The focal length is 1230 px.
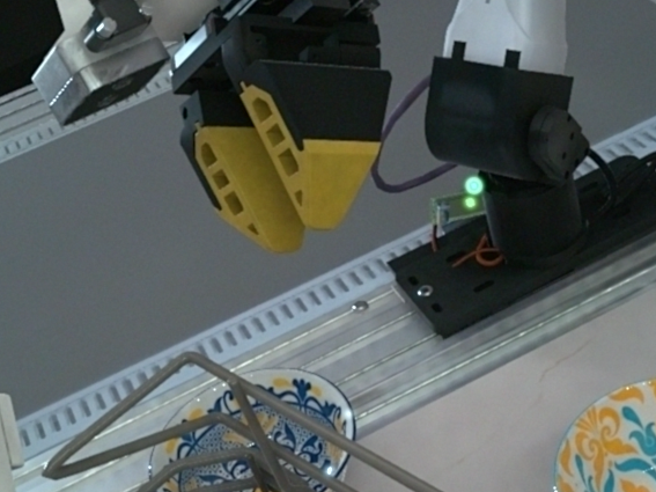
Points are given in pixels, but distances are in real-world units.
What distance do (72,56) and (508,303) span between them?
1.393ft

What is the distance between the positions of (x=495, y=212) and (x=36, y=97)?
0.604 m

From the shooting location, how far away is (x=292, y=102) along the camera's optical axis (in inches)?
18.86

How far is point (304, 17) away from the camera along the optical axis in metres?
0.496

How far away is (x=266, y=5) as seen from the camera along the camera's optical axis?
0.492m

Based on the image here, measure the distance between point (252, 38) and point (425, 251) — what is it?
1.366 feet

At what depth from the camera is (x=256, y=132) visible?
0.537 metres

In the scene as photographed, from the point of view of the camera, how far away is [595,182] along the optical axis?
0.871m

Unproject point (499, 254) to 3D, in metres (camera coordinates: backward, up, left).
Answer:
(-0.838, -0.006, -0.117)

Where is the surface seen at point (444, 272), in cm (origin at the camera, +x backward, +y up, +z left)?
(-84.0, -1.8, -8.0)

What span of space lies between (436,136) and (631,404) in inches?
8.60

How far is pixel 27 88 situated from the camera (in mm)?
1262

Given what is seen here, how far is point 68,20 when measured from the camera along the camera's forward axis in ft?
1.578

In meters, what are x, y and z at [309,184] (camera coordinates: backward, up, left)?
(-0.485, 0.024, 0.007)

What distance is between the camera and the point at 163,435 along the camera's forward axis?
1.613 ft

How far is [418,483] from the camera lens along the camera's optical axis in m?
0.400

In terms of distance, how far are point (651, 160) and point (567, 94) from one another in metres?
0.103

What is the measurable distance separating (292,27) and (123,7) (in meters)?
0.068
